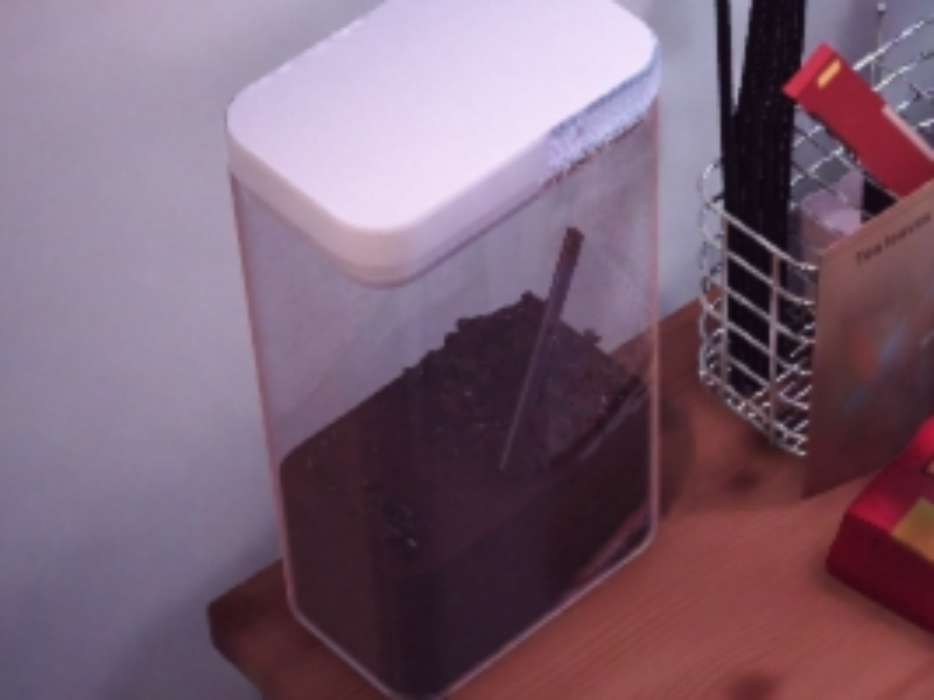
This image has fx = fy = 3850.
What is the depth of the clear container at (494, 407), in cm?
161.8
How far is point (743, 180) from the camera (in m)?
1.708
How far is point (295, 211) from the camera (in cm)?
145.3
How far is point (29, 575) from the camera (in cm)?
160.6
